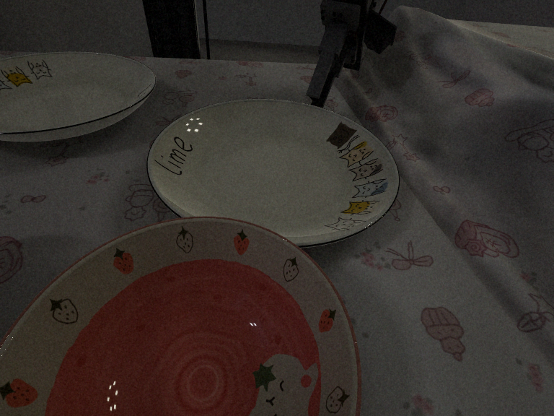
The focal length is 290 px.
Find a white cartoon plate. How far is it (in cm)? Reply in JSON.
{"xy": [252, 168], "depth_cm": 26.8}
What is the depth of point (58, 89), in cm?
35.0
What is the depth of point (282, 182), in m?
0.257
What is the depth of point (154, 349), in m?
0.145
